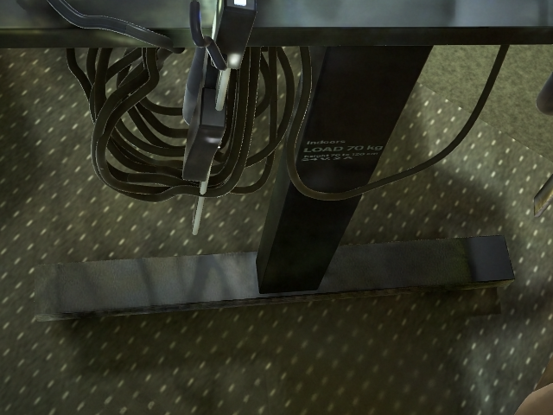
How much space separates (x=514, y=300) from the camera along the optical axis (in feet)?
3.753

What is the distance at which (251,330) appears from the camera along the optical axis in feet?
3.542

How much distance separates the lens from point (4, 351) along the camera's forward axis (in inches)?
40.54

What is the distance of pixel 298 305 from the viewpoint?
43.42 inches

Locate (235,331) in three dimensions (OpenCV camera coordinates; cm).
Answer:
(-5.7, 17.2, 107.6)

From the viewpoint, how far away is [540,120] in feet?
4.314

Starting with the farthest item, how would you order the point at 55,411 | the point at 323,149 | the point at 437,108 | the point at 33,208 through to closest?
the point at 437,108
the point at 33,208
the point at 55,411
the point at 323,149

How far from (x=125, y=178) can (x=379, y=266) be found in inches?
23.15

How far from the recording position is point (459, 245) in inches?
43.31

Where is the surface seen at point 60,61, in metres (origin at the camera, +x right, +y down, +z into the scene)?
(-0.344, -0.231, 1.232)

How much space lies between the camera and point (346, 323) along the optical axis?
1.099m

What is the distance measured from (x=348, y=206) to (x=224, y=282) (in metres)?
0.289

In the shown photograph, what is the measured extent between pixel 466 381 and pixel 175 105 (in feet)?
1.969

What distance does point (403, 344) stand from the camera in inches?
43.14

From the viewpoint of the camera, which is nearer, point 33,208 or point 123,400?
point 123,400

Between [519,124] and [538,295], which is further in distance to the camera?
[519,124]

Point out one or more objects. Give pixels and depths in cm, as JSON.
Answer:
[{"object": "black cord", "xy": [58, 5], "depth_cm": 37.9}]

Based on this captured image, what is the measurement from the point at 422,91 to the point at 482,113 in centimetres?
11.2
